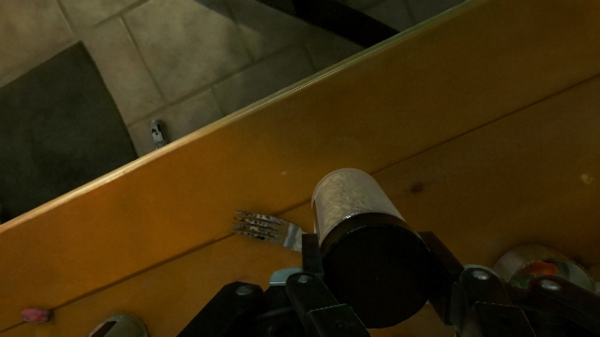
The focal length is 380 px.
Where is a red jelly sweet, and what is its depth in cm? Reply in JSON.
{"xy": [39, 315], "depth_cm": 33.1}
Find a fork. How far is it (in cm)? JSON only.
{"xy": [292, 237], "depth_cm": 30.4}
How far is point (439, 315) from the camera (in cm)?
13.8
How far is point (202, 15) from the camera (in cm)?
113.6
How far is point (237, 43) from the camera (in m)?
1.14
